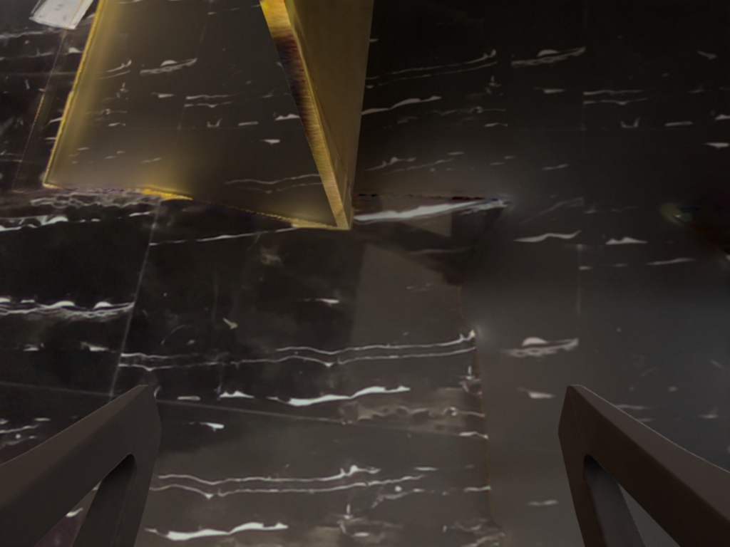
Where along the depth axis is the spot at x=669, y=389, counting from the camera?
67.7cm.

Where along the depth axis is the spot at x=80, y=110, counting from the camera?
100.2cm.

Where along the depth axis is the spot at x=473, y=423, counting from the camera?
70.9cm.

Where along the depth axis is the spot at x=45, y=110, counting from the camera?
102.0cm.

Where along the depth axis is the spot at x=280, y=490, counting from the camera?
73.1cm.

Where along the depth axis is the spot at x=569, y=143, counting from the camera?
79.9cm.

